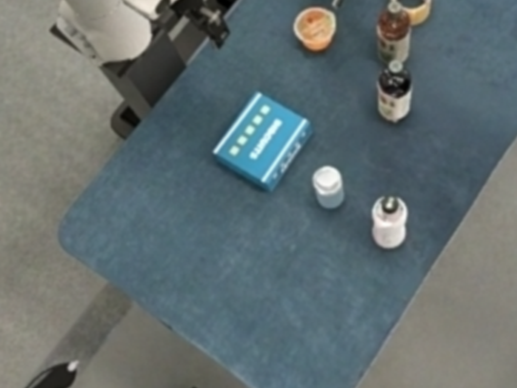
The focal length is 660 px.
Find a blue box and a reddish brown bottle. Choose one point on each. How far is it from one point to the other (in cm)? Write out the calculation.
Blue box: pixel (248, 150), depth ≈ 137.0 cm
Reddish brown bottle: pixel (394, 30), depth ≈ 132.2 cm
Gap in the image plane ≈ 38.3 cm
Depth gap = 137.0 - 132.2 = 4.8 cm
Distance = √(gap in the image plane² + depth gap²) = √(38.3² + 4.8²) = 38.6 cm
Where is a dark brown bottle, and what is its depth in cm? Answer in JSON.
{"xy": [397, 111], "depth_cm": 137.5}
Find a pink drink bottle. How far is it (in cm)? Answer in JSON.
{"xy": [393, 224], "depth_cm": 120.2}
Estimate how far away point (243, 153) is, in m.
1.369
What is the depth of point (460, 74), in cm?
144.9
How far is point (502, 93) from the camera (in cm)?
143.4
